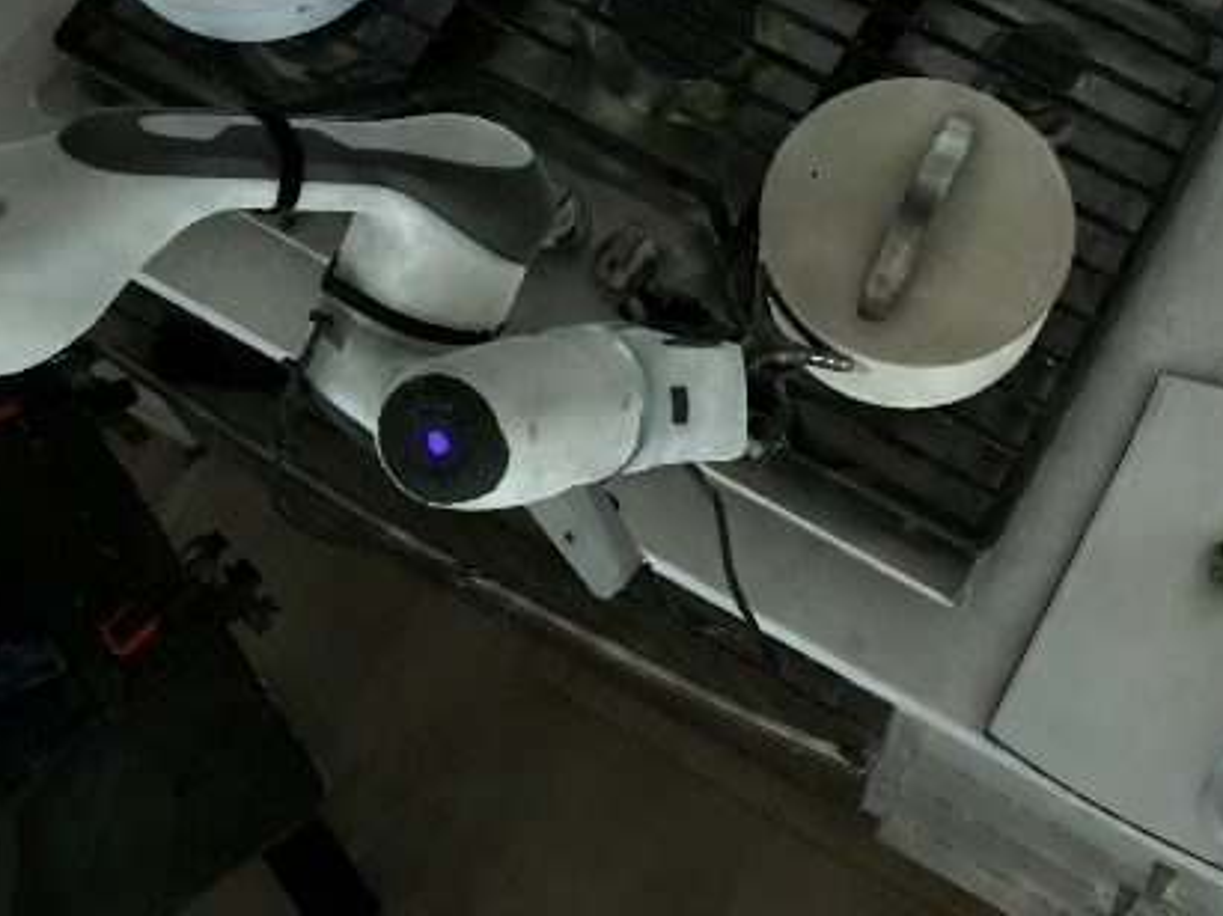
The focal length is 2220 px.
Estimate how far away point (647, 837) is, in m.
2.357
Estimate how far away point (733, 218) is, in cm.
160.7
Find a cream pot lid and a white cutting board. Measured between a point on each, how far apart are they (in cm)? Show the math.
Cream pot lid: pixel (929, 224), depth ~ 141.9 cm
White cutting board: pixel (1153, 623), depth ~ 148.6 cm
Offset across the image ~ 30.7 cm
Depth offset = 148.6 - 141.9 = 6.7 cm
Total distance = sqrt(offset across the image**2 + depth offset**2) = sqrt(30.7**2 + 6.7**2) = 31.4 cm
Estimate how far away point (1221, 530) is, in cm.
150.9
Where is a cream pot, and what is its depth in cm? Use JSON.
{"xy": [801, 343], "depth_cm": 143.7}
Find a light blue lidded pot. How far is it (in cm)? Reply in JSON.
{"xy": [302, 7], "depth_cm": 153.3}
